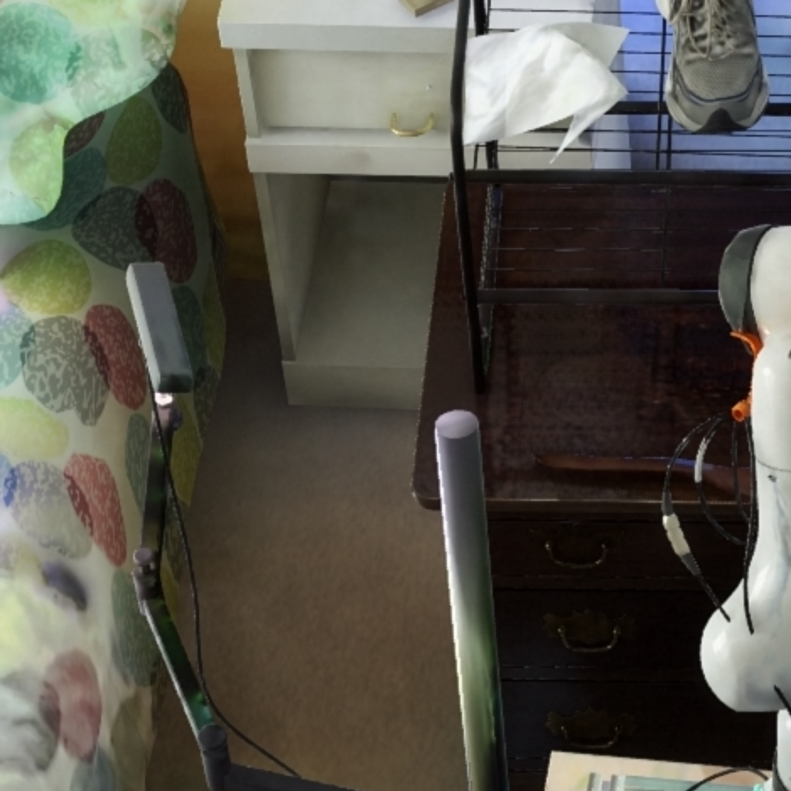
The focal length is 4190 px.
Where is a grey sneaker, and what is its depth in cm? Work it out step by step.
Pixel: (700, 81)
Edges: (669, 69), (762, 59)
Apparent size = √((762 - 669)² + (69 - 59)²) = 94 px
Actual size ≈ 9.6 cm
Distance = focal length × actual size / apparent size = 4190 × 9.6 / 94 = 427.9 cm
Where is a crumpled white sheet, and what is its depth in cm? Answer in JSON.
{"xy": [572, 76], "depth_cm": 430.4}
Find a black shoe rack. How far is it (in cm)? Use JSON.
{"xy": [780, 177], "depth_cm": 426.2}
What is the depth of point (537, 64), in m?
4.323
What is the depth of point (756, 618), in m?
3.809
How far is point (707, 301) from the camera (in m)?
4.399
